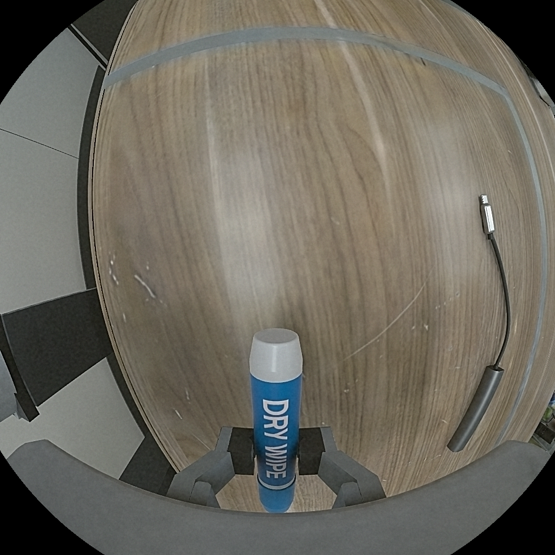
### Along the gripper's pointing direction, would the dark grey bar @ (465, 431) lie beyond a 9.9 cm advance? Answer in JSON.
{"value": false}

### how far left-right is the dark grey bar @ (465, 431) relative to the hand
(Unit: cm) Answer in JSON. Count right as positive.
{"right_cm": 20.3}

